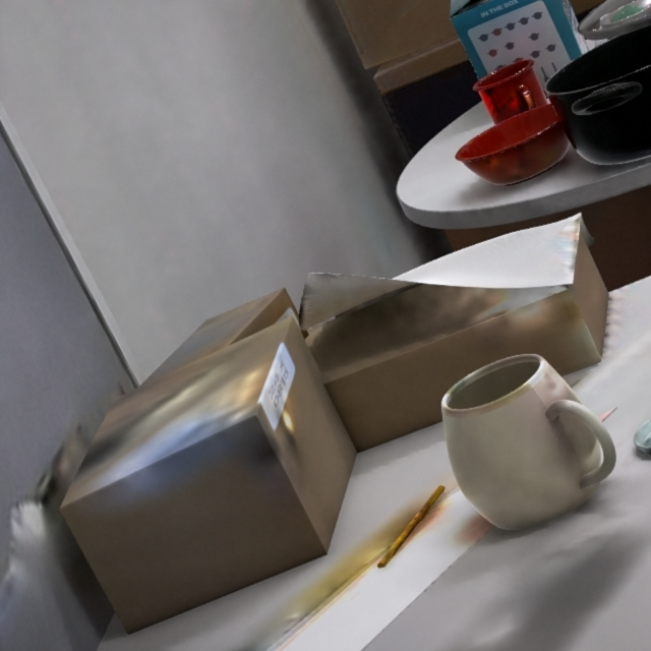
Input: Quick sanity check: the yellow pencil @ (391, 551) more than 80 centimetres out from the camera? Answer yes or no.
Output: yes
Input: camera to the cream mug @ (508, 420) distance pls
Round it. Don't use digits.
Output: one hundred fifty-six centimetres
Input: What's the range from the camera to the long parcel @ (492, 319)? Round it. Don't use digits.
Output: one hundred eighty-six centimetres
Input: Is the separation between the surface at (381, 510) and the camera under 90 centimetres? Answer yes or no.
Output: no
